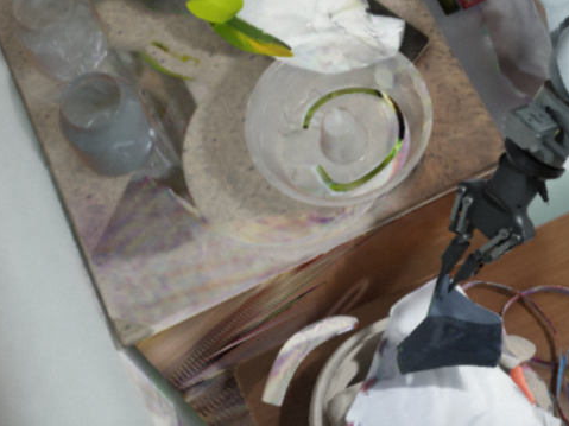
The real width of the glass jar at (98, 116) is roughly 0.10 meters.
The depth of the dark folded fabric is 1.53 meters.
